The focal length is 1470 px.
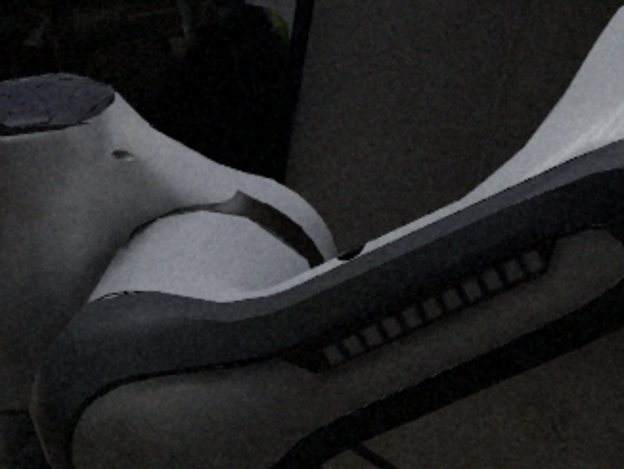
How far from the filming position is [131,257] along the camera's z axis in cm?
57.6

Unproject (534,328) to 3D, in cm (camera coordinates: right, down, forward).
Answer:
(7.6, 3.2, 50.2)

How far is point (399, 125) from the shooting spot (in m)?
2.625

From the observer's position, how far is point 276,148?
2.273m

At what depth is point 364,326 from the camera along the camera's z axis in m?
0.500

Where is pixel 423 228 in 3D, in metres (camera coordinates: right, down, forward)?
(0.038, -0.002, 0.503)

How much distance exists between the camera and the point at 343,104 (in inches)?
97.62

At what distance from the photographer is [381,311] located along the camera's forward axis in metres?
0.498

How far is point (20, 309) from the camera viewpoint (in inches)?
23.65

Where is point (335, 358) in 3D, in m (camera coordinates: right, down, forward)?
(0.008, 0.043, 0.503)

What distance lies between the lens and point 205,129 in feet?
7.028

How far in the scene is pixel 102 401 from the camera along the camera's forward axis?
512 millimetres
